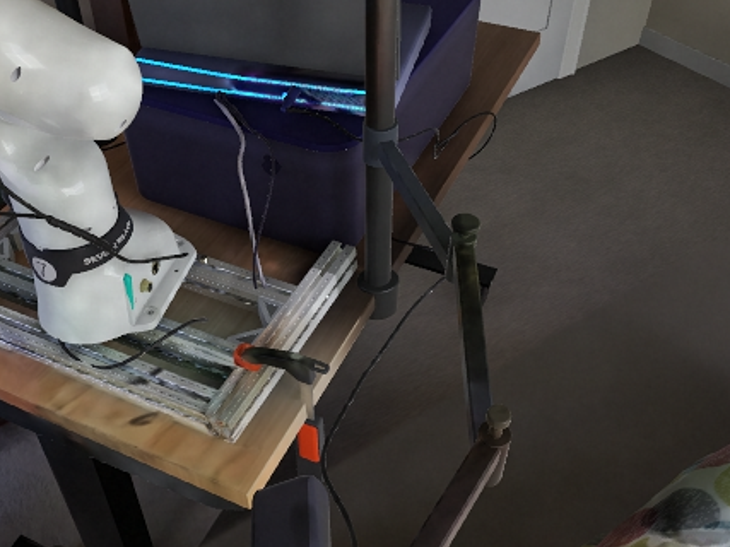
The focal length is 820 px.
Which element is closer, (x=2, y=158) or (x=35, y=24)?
(x=35, y=24)

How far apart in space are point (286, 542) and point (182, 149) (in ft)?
2.75

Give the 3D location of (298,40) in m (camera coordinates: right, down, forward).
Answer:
(-0.088, -0.309, 1.074)

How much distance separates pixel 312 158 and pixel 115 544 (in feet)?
2.18

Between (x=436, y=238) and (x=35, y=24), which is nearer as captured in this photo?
(x=35, y=24)

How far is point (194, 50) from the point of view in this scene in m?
1.13

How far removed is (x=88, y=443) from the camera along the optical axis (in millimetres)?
1005

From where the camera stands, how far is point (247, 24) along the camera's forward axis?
3.528 ft

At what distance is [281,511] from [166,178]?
2.855ft

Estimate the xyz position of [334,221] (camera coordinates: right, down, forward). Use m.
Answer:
(-0.043, -0.073, 1.137)

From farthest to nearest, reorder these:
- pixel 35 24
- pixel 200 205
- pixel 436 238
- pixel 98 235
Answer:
pixel 200 205 > pixel 98 235 > pixel 436 238 > pixel 35 24

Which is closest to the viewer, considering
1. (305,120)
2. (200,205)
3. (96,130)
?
(96,130)

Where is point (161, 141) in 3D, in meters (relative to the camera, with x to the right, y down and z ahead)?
(-0.295, -0.192, 1.169)

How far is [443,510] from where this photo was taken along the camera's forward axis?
0.57 meters

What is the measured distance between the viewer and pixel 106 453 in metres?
1.00

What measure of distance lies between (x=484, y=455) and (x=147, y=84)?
779 mm

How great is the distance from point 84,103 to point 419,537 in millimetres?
485

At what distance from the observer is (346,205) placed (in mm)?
1125

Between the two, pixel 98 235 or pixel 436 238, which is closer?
pixel 436 238

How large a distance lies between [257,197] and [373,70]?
1.076 feet

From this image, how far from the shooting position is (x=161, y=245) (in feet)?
3.42

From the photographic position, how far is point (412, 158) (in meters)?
1.33

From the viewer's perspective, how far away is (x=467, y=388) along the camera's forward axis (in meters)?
0.68
